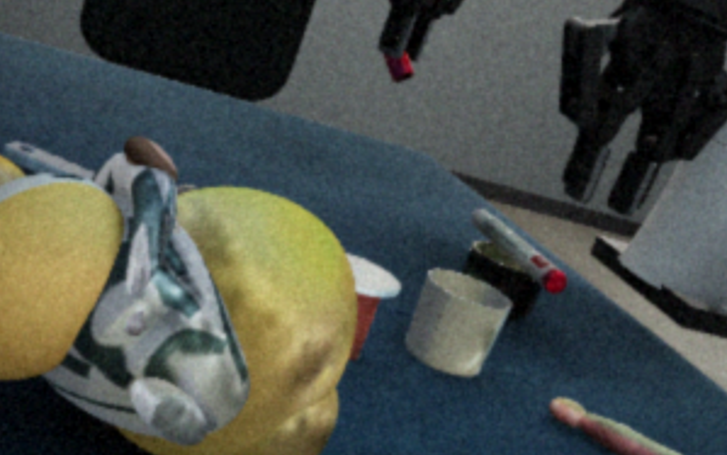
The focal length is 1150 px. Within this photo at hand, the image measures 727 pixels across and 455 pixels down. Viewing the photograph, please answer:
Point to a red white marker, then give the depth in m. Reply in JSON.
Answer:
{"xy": [497, 234], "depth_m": 0.824}

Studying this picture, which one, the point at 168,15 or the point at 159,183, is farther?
the point at 168,15

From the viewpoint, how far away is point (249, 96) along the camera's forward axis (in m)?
2.378

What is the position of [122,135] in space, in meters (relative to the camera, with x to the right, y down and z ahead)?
(-0.186, -0.071, 0.912)

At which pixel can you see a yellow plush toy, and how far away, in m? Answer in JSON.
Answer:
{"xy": [234, 371], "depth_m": 0.410}

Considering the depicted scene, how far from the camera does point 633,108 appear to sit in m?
0.671

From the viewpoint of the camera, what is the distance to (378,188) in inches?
41.56

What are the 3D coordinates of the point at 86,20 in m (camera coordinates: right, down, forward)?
(-0.516, -0.386, 2.212)

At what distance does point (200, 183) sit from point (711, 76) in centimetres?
37.7

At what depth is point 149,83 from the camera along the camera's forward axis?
1.126 meters

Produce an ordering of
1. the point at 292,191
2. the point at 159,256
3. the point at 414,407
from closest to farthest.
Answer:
the point at 159,256 → the point at 414,407 → the point at 292,191

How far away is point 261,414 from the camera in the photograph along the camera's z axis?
42.8 cm

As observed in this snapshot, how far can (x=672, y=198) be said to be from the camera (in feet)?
3.403

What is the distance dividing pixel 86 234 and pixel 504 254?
1.579 feet

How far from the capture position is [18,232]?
39.9cm

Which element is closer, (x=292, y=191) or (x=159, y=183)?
(x=159, y=183)

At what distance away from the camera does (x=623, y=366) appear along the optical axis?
31.64 inches

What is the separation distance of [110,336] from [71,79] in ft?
2.215

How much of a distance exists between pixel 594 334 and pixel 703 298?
0.200 m

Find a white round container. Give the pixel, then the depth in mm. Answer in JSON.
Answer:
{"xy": [451, 302], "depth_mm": 652}
